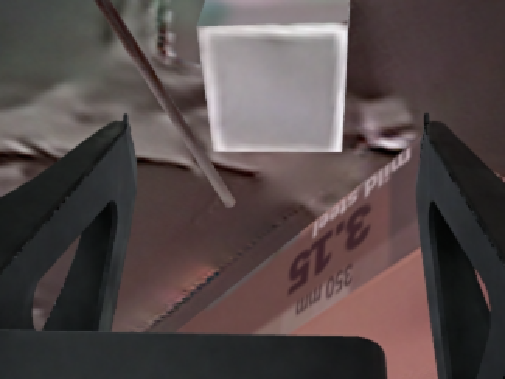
### does the thin rod at (212,173) fall within 10 centimetres of gripper tips
Yes.

### Sideways distance, fingertips to the small white block at (286,39)?
About 0.2 centimetres right.

### What is the lateral distance, with direction, from the gripper tips to the point at (313,243)?
Estimate: 1.0 centimetres right.

### How far forward is the point at (313,243), measured from the fingertips along where the gripper points?
Estimated 3.8 centimetres.

### 5.4 centimetres forward along the gripper axis — would that still leave it short of the small white block at (286,39)?
No.

